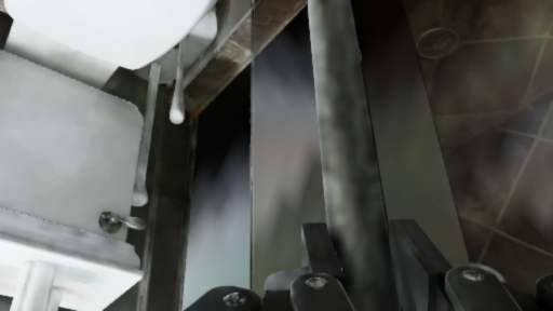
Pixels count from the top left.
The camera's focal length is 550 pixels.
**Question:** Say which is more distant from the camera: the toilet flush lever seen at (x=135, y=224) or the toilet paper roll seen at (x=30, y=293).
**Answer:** Probably the toilet flush lever.

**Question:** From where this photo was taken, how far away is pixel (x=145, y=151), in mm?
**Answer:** About 1263mm.

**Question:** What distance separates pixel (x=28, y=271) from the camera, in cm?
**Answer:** 89.7cm.

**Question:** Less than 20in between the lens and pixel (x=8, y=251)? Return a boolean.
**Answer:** False

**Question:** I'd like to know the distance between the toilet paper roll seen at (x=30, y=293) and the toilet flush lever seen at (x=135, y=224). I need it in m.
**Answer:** About 0.210m.

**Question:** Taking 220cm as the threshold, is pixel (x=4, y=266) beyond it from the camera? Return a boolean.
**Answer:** False

